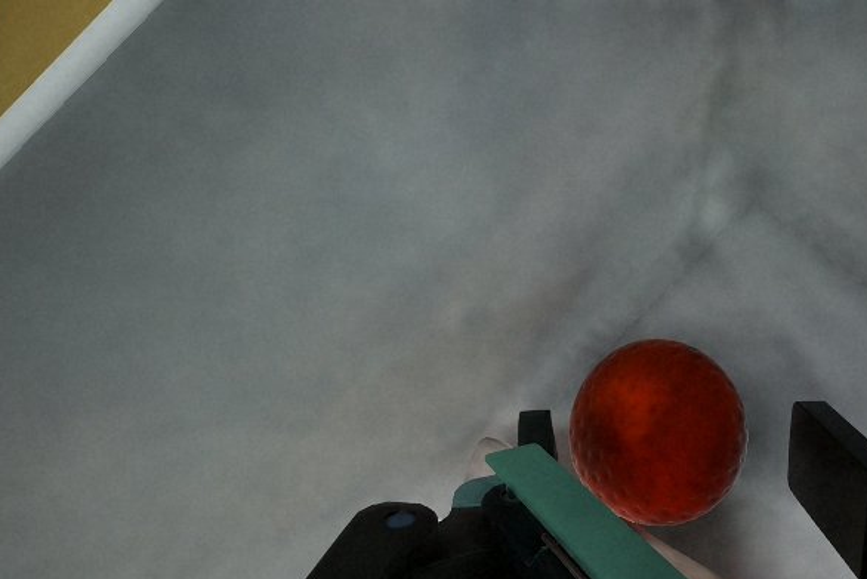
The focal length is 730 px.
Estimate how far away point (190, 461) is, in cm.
13.6
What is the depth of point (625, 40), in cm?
13.6
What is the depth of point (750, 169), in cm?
20.9
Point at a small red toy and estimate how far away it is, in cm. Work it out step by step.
Pixel: (660, 393)
Opposite edges: (592, 371), (727, 494)
Apparent size = sqrt((727 - 592)**2 + (494 - 371)**2) = 183 px
Physical size ~ 4.3 cm
Depth = focal length * physical size / apparent size = 730 * 4.3 / 183 = 17.2 cm
